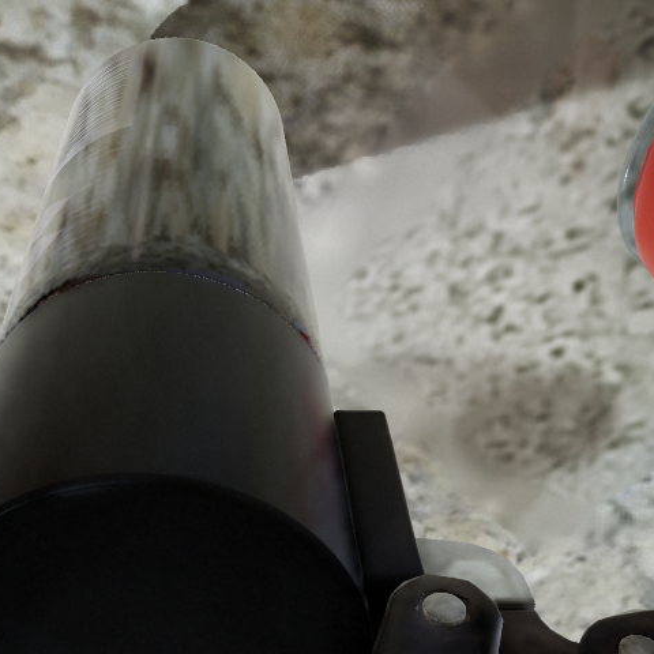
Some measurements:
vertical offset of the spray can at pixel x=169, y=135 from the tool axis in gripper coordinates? up by 28 millimeters
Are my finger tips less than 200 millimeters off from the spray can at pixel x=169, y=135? yes
